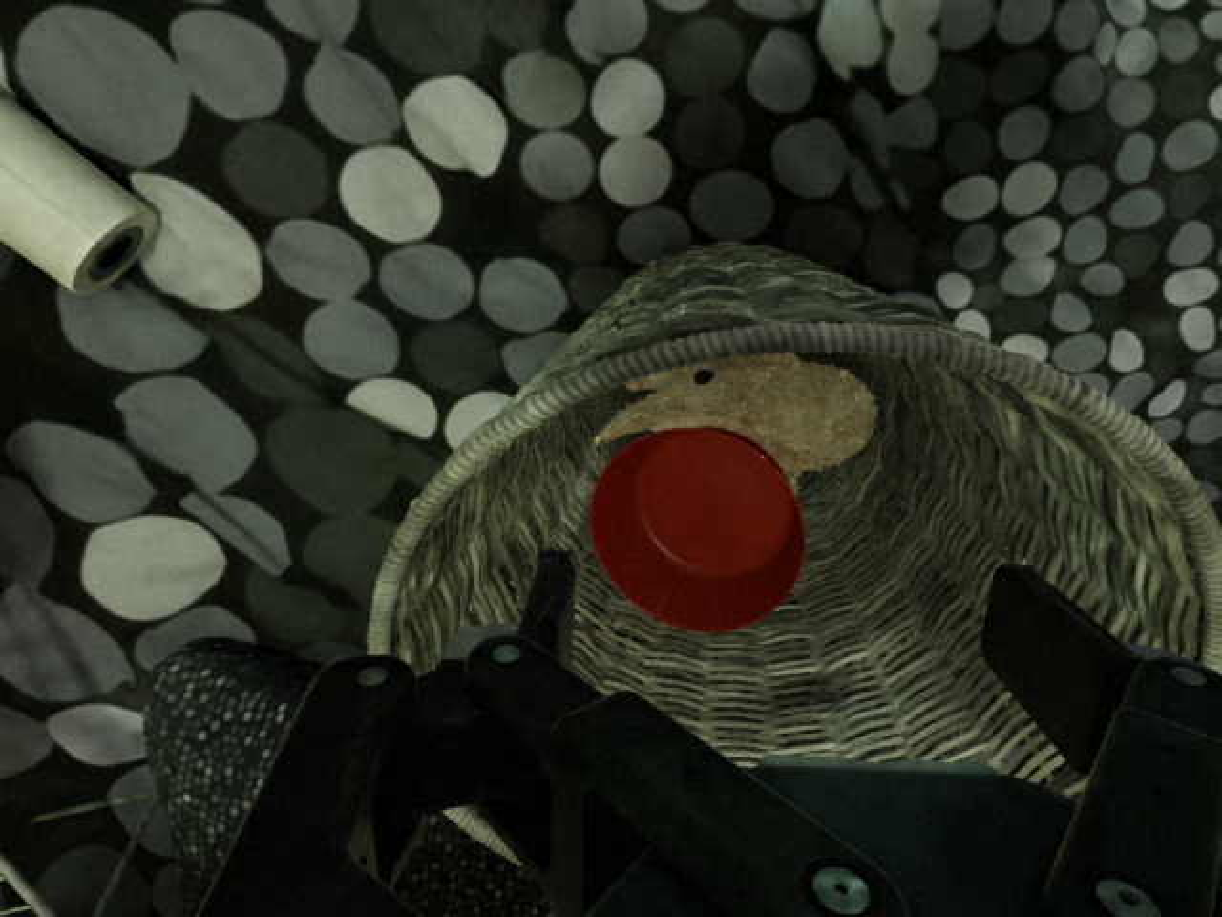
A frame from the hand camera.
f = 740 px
distance from the red bowl located at <695, 562> to the lint roller located at <77, 239> is roughly 377 mm
The red bowl located at <695, 562> is roughly 119 mm across.
